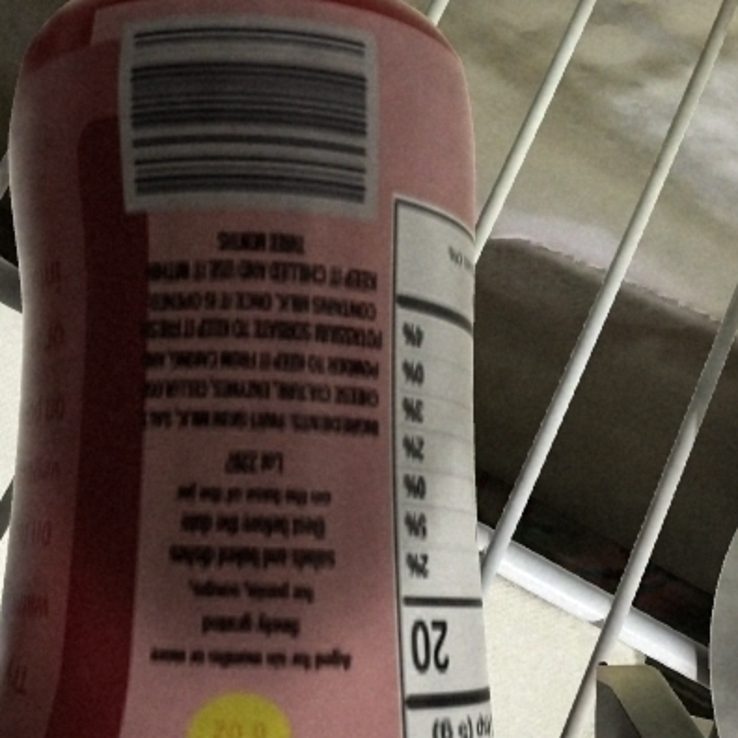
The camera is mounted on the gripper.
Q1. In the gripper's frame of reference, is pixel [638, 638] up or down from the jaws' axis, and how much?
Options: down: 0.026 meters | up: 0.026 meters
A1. down: 0.026 meters

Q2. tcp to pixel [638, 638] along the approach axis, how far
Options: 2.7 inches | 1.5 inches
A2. 2.7 inches

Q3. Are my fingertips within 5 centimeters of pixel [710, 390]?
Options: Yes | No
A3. No

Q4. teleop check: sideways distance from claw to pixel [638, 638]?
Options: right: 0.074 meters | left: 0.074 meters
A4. right: 0.074 meters

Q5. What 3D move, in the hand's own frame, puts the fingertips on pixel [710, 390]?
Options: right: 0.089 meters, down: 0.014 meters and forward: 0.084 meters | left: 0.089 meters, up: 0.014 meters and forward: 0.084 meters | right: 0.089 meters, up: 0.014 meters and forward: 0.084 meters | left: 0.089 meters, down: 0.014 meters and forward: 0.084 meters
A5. right: 0.089 meters, up: 0.014 meters and forward: 0.084 meters

